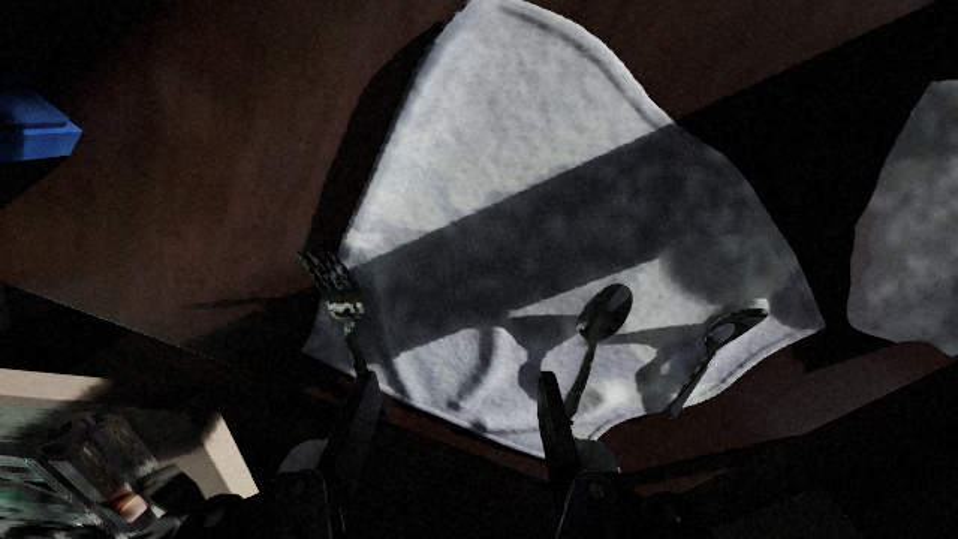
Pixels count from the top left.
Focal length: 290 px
**Give the two-axis move, ignoring depth, that centers the gripper on pixel (359, 45). Use millimeters.**
left 46 mm / up 129 mm

**Left or right: which way must the jaws travel to line up with the silver utensil near (336, 300)?**
left

**Measured only along the gripper's pointing direction, how far away from the fingertips is the silver utensil near (336, 300), in millimeters?**
70 mm

**Give the horizontal offset in the image from the fingertips to the spoon near (614, 310). Use millimeters.**
right 101 mm

**50 mm forward along the gripper axis — would that still leave it short of the spoon near (614, 310)? Write 1 for yes and 0 for no.**
1

**TCP to pixel (401, 131), side/vertical/depth components, in millimeters?**
left 29 mm / up 94 mm / forward 69 mm

**from the fingertips, is pixel (942, 295) under 700 mm away
Write 1 for yes and 0 for no.**
1

**How much approach distance remains between the fingertips and pixel (359, 45), in millimeters?**
77 mm

